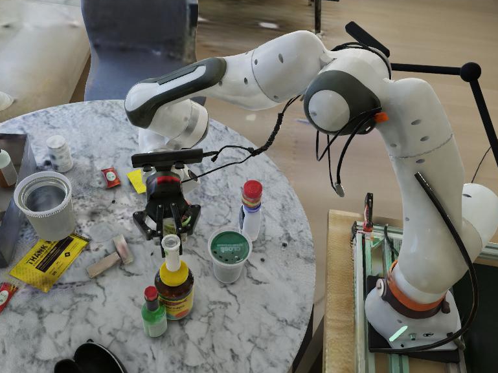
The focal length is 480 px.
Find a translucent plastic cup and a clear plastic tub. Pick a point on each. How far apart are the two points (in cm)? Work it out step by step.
Translucent plastic cup: pixel (223, 263), depth ≈ 102.6 cm
Clear plastic tub: pixel (55, 229), depth ≈ 108.1 cm
Gap in the image plane ≈ 39.1 cm
Depth gap = 108.1 − 102.6 = 5.5 cm
Distance = √(gap in the image plane² + depth gap²) = √(39.1² + 5.5²) = 39.5 cm
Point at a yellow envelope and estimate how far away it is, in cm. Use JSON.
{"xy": [45, 262], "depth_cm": 109.9}
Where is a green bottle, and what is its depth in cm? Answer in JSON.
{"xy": [157, 309], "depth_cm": 94.9}
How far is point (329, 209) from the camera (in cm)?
134.9
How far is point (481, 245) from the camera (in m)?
0.828
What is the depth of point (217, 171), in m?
1.346
